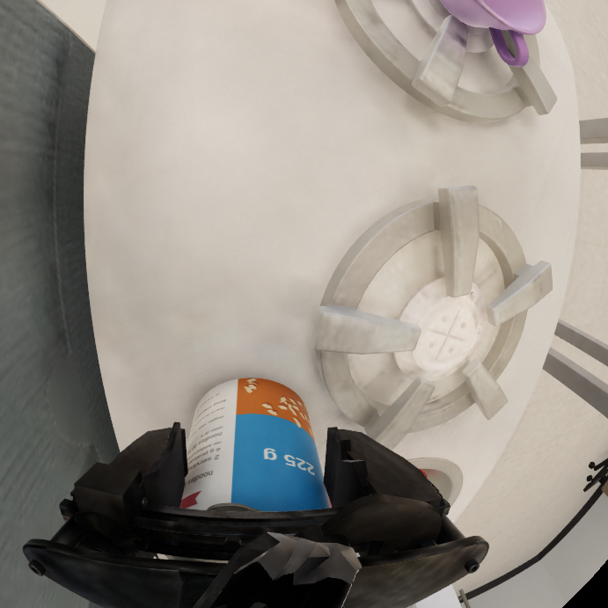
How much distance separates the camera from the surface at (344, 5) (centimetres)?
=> Roughly 9.2 centimetres.
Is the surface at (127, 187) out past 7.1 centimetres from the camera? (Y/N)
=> Y
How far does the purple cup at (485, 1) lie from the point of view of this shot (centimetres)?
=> About 8.8 centimetres.
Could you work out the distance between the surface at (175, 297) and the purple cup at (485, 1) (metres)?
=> Roughly 0.219 metres.
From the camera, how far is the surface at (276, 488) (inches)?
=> About 3.5 inches.
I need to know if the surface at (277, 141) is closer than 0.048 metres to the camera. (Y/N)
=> N
